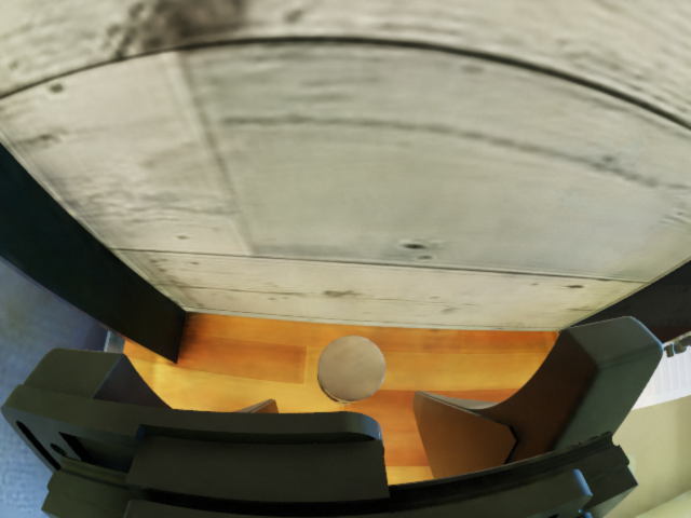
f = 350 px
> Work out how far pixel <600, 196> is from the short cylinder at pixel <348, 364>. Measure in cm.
11.8
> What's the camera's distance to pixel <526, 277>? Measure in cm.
16.5
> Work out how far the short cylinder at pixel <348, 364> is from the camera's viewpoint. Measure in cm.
14.0
